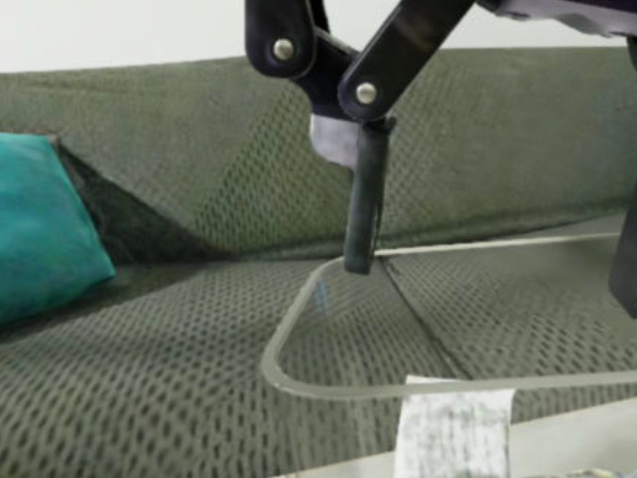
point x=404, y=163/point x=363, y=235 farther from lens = point x=404, y=163
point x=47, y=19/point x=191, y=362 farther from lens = point x=47, y=19
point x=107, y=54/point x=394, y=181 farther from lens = point x=107, y=54
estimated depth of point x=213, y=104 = 0.868 m
